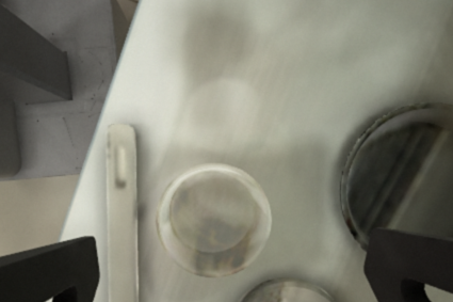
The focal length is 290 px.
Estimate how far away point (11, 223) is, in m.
1.01
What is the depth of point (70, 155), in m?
0.75
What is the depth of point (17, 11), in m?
0.72
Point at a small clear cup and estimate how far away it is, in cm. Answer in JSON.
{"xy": [222, 219], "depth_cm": 16.3}
